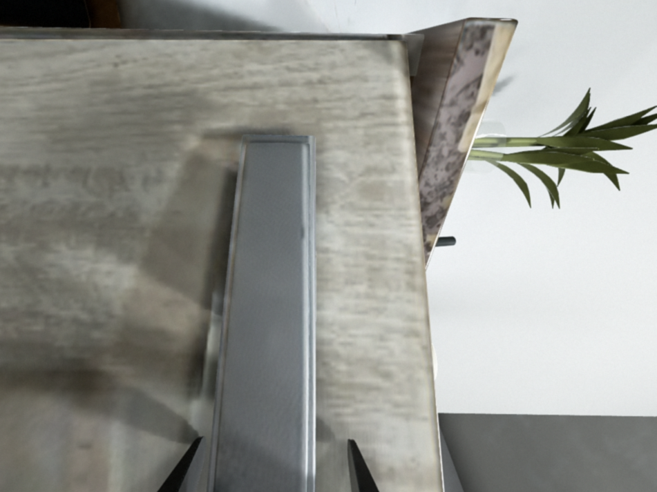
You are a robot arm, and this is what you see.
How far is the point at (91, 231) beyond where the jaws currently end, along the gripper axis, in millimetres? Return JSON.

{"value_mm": 26}

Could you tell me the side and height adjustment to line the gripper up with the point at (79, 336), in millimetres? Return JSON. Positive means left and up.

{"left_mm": 60, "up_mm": 25}

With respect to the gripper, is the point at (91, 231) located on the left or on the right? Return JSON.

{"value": "left"}

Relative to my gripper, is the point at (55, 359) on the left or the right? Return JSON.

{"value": "left"}

